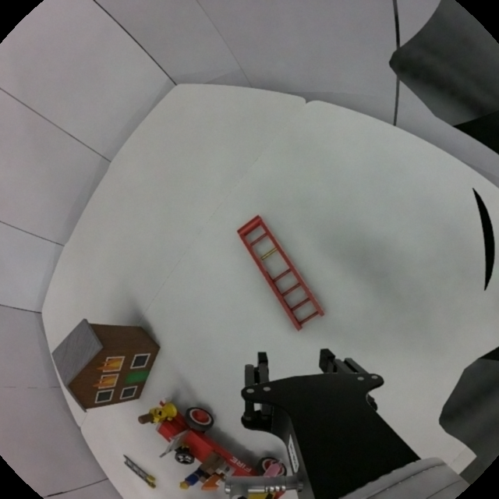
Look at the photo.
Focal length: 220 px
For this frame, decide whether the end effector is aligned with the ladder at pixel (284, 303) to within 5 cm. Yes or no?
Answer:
yes
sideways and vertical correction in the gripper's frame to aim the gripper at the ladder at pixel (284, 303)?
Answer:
Aligning the claw with the ladder at pixel (284, 303) in the gripper frame takes 1 cm to the right and 4 cm up.
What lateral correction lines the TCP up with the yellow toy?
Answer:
Estimate: 18 cm to the left.
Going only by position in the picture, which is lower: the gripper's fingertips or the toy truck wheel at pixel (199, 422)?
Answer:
In the picture, the toy truck wheel at pixel (199, 422) appears lower than the gripper's fingertips.
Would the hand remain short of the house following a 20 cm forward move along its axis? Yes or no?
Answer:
no
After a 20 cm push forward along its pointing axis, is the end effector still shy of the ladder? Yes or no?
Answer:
no
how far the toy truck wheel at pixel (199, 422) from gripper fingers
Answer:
22 cm.
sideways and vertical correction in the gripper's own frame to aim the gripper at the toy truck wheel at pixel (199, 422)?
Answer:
To line the gripper up with the toy truck wheel at pixel (199, 422) in its own frame, it should move 11 cm to the left and 16 cm down.
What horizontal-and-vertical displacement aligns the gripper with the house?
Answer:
27 cm to the left and 9 cm down to line up with the house.
